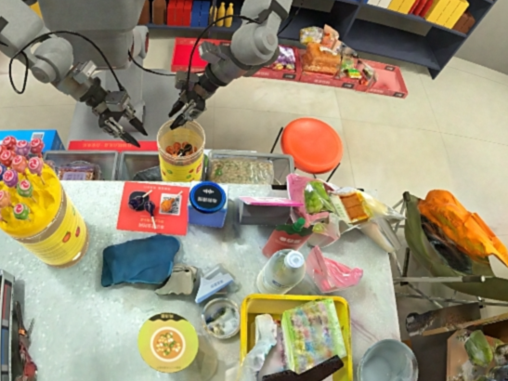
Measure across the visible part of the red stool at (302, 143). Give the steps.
Physical span ≈ 31.1 cm
Opposite edges: (278, 132), (340, 160)
Apparent span = √((340 − 278)² + (160 − 132)²) = 68 px
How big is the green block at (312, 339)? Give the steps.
Physical span ≈ 11.4 cm
Opposite edges: (303, 303), (318, 364)
Apparent span = √((318 − 303)² + (364 − 303)²) = 63 px
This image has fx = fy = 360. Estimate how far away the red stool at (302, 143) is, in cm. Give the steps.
Distance = focal length × physical span / apparent span = 360 × 31.1 / 68 = 164.6 cm
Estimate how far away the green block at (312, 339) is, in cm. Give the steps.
Distance = focal length × physical span / apparent span = 360 × 11.4 / 63 = 65.1 cm
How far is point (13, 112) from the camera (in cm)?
168.0
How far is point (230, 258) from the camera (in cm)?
78.0
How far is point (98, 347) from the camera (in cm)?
63.3
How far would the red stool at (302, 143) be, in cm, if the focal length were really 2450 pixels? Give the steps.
Distance = focal length × physical span / apparent span = 2450 × 31.1 / 68 = 1120.5 cm
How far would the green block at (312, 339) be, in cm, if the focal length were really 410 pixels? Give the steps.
Distance = focal length × physical span / apparent span = 410 × 11.4 / 63 = 74.2 cm
